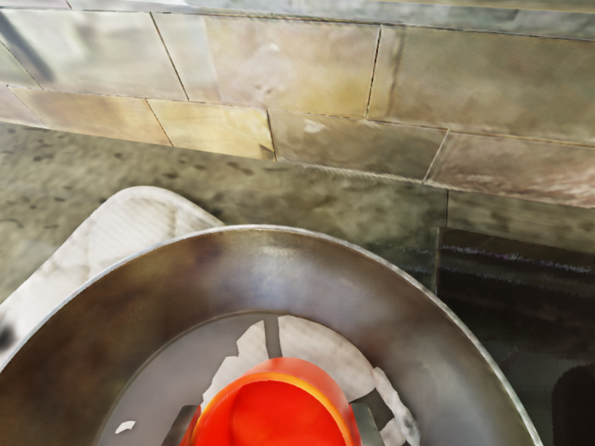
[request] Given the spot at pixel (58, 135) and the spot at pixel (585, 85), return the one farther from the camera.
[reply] The spot at pixel (58, 135)
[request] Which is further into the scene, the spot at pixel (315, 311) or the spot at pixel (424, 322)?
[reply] The spot at pixel (315, 311)
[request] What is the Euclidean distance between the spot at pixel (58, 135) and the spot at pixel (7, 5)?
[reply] 0.102 m
